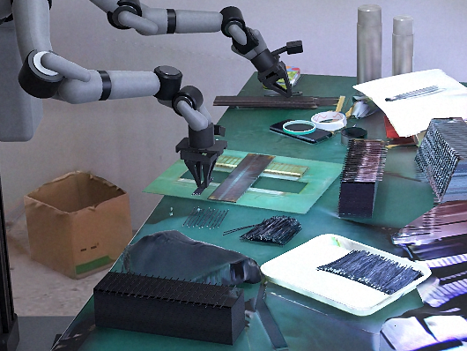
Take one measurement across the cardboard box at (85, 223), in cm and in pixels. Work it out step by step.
Physical span ~ 33.5 cm
Endpoints: (28, 231), (131, 218)
Span in the image = sqrt((131 - 28)**2 + (231 - 218)**2) = 104 px
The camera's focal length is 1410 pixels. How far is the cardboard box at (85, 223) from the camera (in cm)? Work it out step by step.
Distance = focal length * physical span / span in the image = 1410 * 33.5 / 104 = 454.2 cm
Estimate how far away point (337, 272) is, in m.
2.787
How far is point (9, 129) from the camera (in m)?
3.298
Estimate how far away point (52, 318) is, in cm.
380.6
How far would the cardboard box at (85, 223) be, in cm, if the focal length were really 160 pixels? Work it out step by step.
Distance = focal length * physical span / span in the image = 160 * 33.5 / 104 = 51.5 cm
